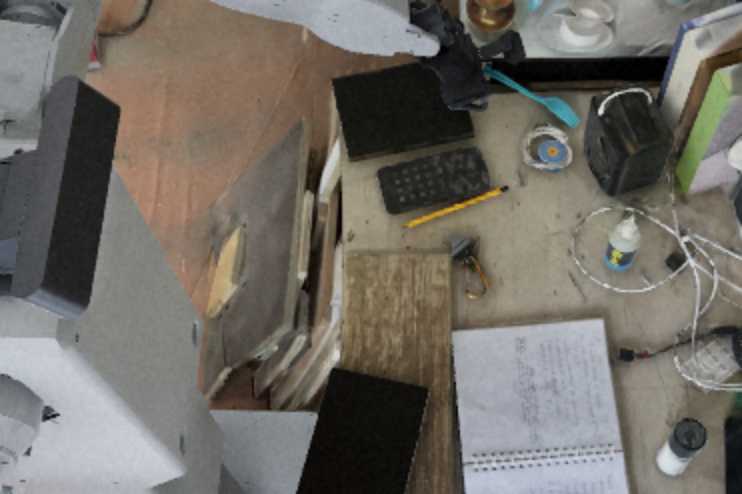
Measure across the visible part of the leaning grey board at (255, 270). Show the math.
Actual span: about 43.3 cm
Edge pixels: (252, 359), (261, 158)
Span in pixels = sqrt((261 - 252)^2 + (359 - 158)^2) = 201 px
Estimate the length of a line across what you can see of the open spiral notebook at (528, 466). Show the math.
Actual span: about 22.6 cm
Edge pixels: (460, 474), (623, 456)
Span in pixels = sqrt((623 - 460)^2 + (474 - 456)^2) = 164 px
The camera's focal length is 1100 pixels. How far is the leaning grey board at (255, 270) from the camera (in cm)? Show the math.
Distance = focal length * actual span / span in pixels = 1100 * 43.3 / 201 = 237.0 cm
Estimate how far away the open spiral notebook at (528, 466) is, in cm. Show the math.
Distance = focal length * actual span / span in pixels = 1100 * 22.6 / 164 = 151.6 cm
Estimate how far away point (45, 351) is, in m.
0.827
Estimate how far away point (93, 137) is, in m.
0.801
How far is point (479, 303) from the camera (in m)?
1.626
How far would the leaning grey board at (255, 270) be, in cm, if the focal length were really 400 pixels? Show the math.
Distance = focal length * actual span / span in pixels = 400 * 43.3 / 201 = 86.2 cm
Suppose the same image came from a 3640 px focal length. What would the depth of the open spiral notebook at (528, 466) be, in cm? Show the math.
Distance = focal length * actual span / span in pixels = 3640 * 22.6 / 164 = 501.6 cm
